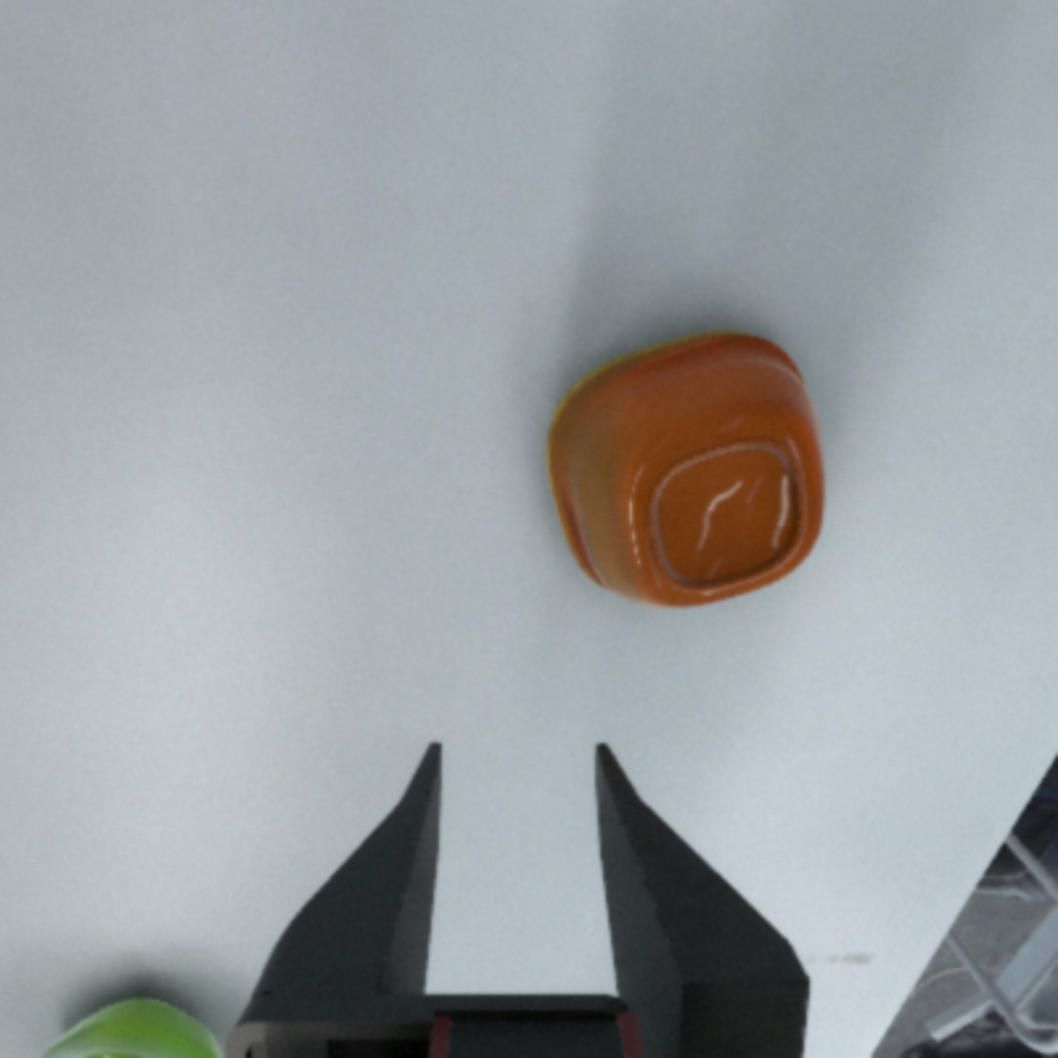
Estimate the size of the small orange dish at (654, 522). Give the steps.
True size ≈ 8.9 cm
Opposite edges: (558, 512), (822, 436)
Apparent size = sqrt((822 - 558)^2 + (512 - 436)^2) = 275 px
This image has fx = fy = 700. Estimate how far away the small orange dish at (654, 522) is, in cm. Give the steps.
Distance = focal length * true size / apparent size = 700 * 8.9 / 275 = 22.7 cm
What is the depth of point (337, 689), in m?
0.291
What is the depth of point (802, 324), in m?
0.245
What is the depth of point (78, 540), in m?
0.253
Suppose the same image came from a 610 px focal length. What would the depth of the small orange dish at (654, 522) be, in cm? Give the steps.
Distance = focal length * true size / apparent size = 610 * 8.9 / 275 = 19.7 cm
